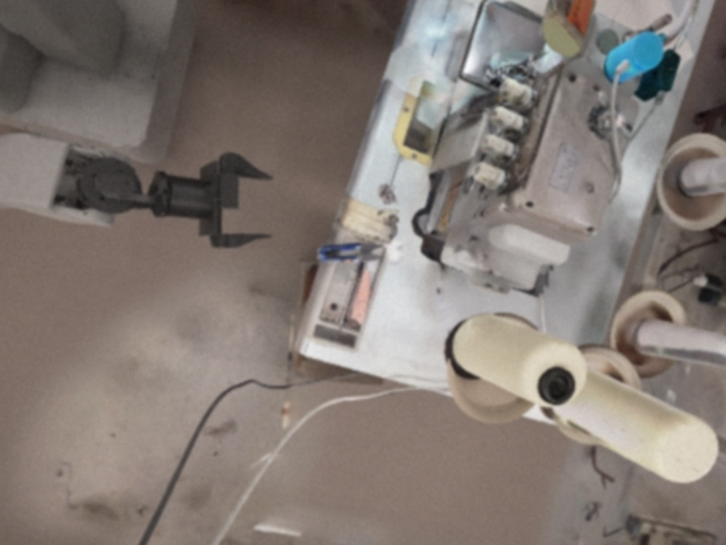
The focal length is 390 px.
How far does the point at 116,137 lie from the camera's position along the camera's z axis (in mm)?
1006

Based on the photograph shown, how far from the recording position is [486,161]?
1.718 feet

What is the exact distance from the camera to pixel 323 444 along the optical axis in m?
1.402

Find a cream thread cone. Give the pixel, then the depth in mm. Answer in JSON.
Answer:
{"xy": [507, 350], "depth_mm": 334}

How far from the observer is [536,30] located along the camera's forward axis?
0.553 m

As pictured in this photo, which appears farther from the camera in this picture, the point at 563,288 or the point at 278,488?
the point at 278,488

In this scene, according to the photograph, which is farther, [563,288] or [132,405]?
[132,405]

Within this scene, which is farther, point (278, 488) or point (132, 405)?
point (278, 488)

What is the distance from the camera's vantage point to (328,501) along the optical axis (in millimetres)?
1416

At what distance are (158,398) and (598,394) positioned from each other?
1310 millimetres

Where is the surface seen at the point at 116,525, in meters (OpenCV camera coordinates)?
(-0.819, 0.840, 1.272)

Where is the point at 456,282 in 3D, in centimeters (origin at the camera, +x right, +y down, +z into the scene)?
(15.7, 1.7, 65.6)

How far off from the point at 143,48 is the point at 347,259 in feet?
2.865

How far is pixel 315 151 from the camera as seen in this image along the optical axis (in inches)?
52.94

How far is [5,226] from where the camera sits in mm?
1169

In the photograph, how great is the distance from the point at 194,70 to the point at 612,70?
123.8 centimetres

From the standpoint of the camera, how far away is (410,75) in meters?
0.623

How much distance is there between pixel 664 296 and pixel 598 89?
0.957 ft

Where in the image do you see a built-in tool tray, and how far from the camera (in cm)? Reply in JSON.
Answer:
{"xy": [332, 310], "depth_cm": 62.9}
